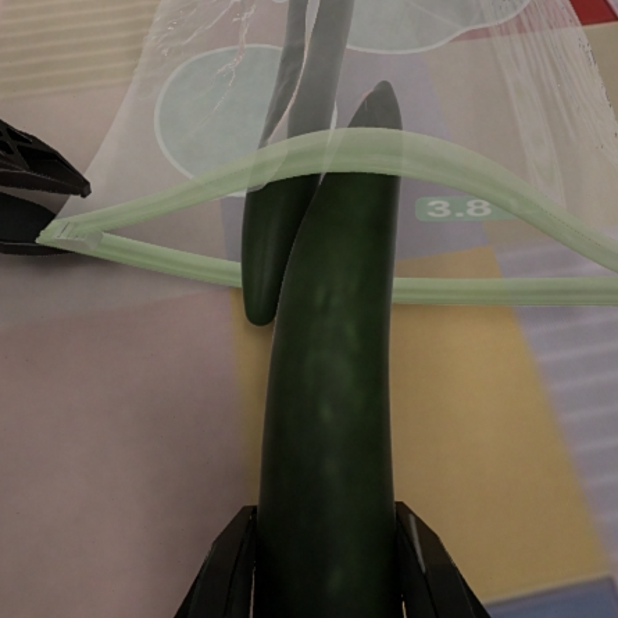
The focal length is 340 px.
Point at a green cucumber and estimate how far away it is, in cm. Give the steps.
Position in the image: (336, 285)
Edges: (264, 415), (390, 413)
Size in the image = sqrt((390 - 264)^2 + (415 - 413)^2) = 126 px
True size: about 3.8 cm
Depth = focal length * true size / size in the image = 340 * 3.8 / 126 = 10.3 cm
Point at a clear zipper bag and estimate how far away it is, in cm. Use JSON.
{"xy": [340, 20], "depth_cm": 10.9}
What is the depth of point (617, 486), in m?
0.148
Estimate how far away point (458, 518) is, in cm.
14.4
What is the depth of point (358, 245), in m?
0.117
